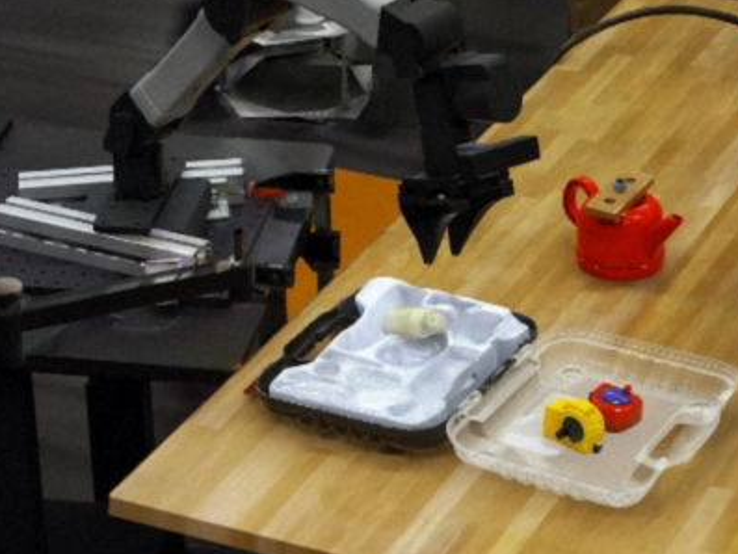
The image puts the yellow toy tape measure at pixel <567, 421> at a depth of 2.91 meters.
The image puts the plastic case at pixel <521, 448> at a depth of 2.93 meters.
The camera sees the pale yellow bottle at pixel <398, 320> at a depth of 3.06 meters.
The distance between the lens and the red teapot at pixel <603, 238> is 3.25 meters.
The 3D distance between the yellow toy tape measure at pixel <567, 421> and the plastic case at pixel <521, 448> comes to 0.06 meters.
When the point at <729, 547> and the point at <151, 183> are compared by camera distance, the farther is the point at <151, 183>.
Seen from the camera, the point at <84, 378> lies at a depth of 4.54 meters.
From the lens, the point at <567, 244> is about 3.36 meters away.
